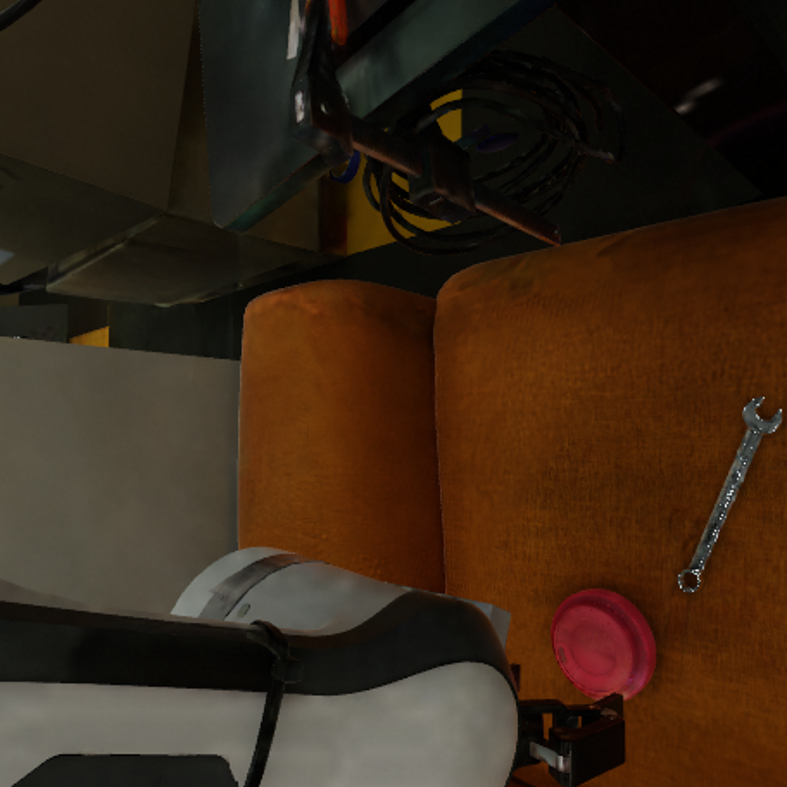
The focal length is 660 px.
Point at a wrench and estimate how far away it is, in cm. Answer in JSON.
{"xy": [741, 465], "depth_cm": 51.4}
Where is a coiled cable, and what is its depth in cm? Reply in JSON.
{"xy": [551, 109], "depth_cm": 40.7}
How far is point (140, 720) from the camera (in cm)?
17.3
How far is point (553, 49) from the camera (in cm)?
119.0
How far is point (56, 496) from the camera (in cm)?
69.6
